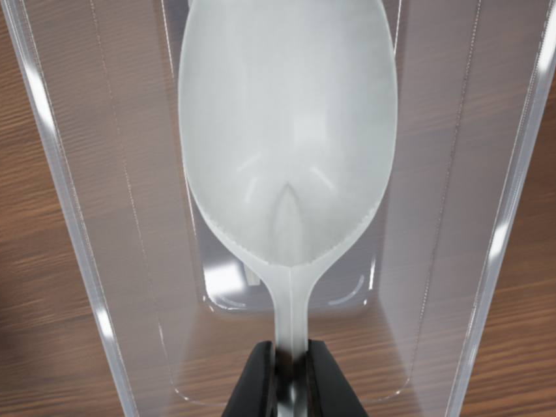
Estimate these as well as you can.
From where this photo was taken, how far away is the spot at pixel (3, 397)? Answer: Around 10.9 inches
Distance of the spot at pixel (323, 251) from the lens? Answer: Around 2.8 inches
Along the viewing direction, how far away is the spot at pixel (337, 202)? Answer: Around 2.8 inches
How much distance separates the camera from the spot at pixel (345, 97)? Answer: Around 2.5 inches
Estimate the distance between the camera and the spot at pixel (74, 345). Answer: Around 10.1 inches
